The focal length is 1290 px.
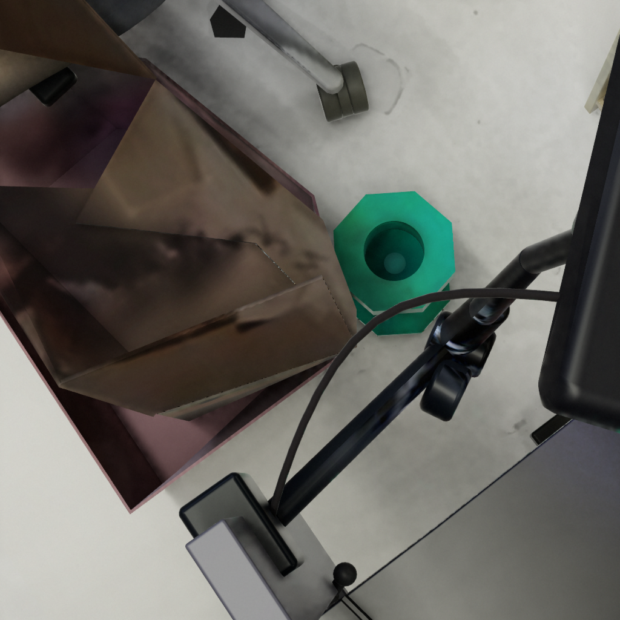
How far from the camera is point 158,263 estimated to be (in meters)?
1.04

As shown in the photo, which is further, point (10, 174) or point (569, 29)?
point (569, 29)

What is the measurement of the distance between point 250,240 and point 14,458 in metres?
0.67

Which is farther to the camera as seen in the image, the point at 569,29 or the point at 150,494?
the point at 569,29

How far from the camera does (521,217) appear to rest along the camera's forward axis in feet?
5.13

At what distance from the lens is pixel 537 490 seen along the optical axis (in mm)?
825

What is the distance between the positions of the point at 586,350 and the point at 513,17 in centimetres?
120.2

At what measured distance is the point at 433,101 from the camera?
5.223 ft

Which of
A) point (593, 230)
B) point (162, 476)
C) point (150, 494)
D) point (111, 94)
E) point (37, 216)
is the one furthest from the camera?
point (162, 476)

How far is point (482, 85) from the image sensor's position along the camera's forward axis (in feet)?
5.22

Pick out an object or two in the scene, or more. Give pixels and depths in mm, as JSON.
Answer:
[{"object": "carton", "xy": [178, 341], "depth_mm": 952}]

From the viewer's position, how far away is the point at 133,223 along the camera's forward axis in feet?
3.41

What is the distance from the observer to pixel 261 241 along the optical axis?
1029mm

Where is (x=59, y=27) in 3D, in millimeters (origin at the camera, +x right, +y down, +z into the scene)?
(-204, -230, 1047)

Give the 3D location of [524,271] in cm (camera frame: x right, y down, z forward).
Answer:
(10.3, -1.9, 62.1)

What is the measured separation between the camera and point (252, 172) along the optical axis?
103.8 centimetres

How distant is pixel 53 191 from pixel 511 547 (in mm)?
480

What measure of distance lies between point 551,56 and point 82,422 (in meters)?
0.73
